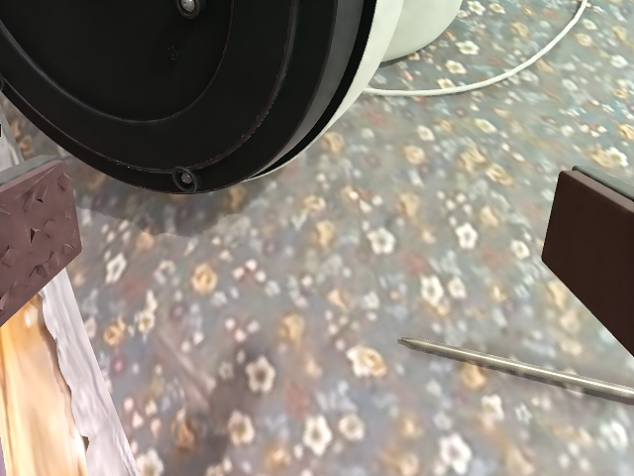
For the fingers to line up with the spot at [217, 90], the hand should shift 1.3 in to the left.
Only counting the approach direction, the spot at [217, 90] is forward of the fingertip plane by 3.2 in.
The separation between the fingertips and the spot at [63, 33] measures 5.9 in.
The horizontal offset in the image from the tool tip to the spot at [157, 77] is 2.3 in to the left.
